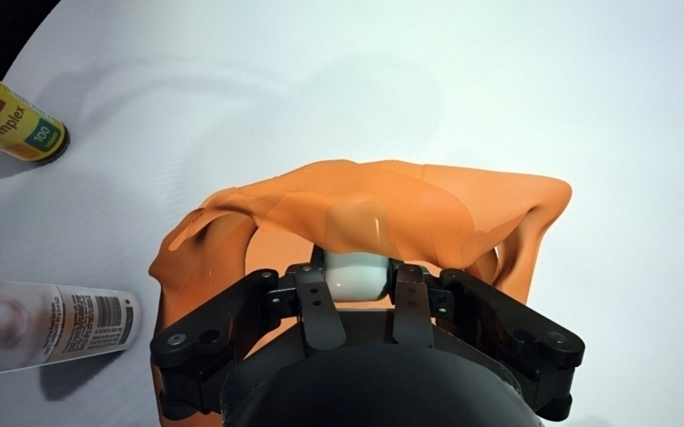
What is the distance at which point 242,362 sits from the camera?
0.089 m

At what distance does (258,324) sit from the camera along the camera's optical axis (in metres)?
0.131

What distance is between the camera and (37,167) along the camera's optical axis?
0.292 m

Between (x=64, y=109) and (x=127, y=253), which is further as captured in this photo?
(x=64, y=109)

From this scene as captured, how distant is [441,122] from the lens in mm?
308

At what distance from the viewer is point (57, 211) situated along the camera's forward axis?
27.8 centimetres

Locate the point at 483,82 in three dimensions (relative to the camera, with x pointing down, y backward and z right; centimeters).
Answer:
(-14.1, -32.3, 15.1)

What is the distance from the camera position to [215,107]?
313 mm

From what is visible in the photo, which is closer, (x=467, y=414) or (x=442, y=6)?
(x=467, y=414)

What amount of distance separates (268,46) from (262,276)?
0.979ft

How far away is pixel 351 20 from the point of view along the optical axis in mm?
350

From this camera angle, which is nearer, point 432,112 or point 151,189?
point 151,189

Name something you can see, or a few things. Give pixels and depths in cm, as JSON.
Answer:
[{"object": "white cylinder container", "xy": [88, 319], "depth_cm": 19.8}]

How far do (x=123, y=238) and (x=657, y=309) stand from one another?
46.5cm

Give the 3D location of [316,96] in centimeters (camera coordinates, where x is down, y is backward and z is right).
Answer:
(-12.3, -31.7, -2.6)

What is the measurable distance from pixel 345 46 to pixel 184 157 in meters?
0.210

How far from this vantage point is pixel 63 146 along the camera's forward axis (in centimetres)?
29.3

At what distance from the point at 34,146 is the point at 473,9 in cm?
47.5
